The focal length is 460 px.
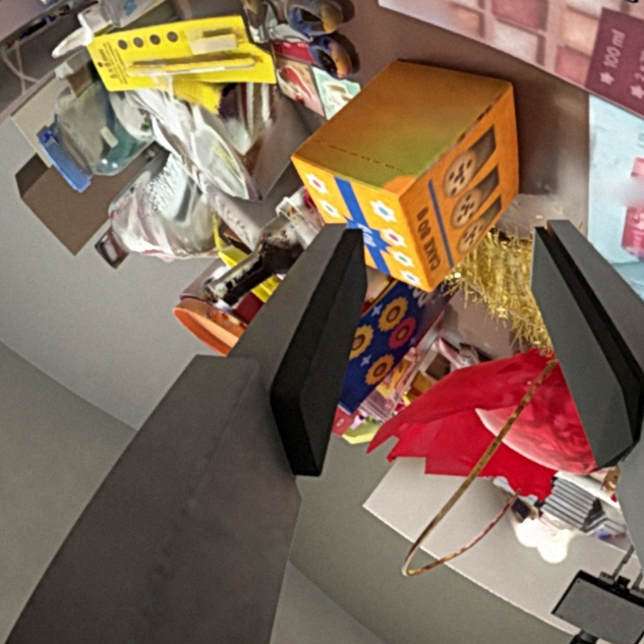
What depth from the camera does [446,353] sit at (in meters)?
0.699

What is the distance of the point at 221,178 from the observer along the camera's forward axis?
461 mm

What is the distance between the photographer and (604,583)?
542mm

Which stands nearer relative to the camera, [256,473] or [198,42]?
[256,473]

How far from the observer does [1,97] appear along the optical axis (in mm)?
344

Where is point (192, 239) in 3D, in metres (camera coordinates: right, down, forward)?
(-0.165, -0.096, 0.560)

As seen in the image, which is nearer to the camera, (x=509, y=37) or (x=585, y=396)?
(x=585, y=396)

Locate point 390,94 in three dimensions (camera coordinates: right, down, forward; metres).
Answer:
(0.037, -0.139, 0.255)

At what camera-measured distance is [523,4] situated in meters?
0.170

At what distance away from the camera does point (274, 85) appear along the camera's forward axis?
0.420 metres

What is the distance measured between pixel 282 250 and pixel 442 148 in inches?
7.69

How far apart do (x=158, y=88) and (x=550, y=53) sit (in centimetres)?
39.0

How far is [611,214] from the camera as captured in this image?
242mm

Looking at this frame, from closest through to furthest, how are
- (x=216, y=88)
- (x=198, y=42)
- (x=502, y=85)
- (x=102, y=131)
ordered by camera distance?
(x=502, y=85), (x=198, y=42), (x=216, y=88), (x=102, y=131)

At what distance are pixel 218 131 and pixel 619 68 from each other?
0.356 m

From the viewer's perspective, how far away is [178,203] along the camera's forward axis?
22.05 inches

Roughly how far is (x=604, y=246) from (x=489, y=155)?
115 mm
